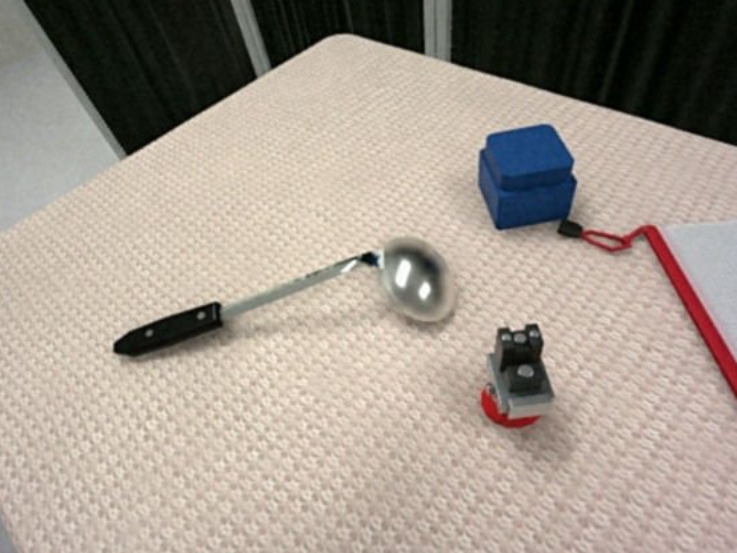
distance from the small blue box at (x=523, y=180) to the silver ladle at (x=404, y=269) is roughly 11.0 cm
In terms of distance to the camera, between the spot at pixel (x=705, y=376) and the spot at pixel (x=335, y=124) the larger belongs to the spot at pixel (x=335, y=124).
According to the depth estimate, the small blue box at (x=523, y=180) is 33.6 cm from the camera.
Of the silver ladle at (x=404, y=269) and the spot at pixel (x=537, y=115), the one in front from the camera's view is the silver ladle at (x=404, y=269).
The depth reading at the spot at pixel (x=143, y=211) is 45.4 cm.
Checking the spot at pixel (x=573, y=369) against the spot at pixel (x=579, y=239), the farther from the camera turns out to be the spot at pixel (x=579, y=239).
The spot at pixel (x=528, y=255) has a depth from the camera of 35.3 cm.
